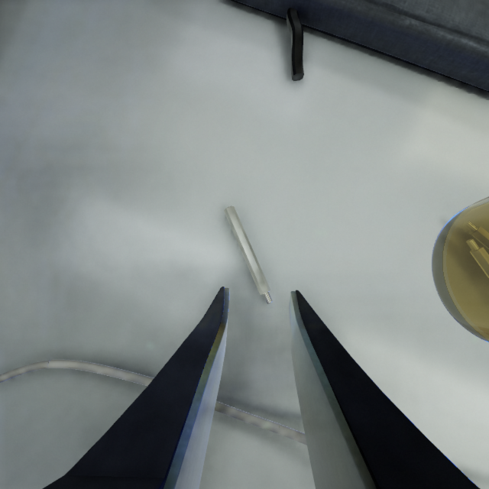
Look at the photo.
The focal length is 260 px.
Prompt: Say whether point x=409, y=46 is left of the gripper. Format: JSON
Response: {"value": false}

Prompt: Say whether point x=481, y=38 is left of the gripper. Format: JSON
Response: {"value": false}

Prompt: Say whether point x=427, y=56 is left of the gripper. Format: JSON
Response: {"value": false}

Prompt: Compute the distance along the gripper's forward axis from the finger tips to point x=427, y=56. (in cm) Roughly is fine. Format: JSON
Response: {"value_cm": 10}

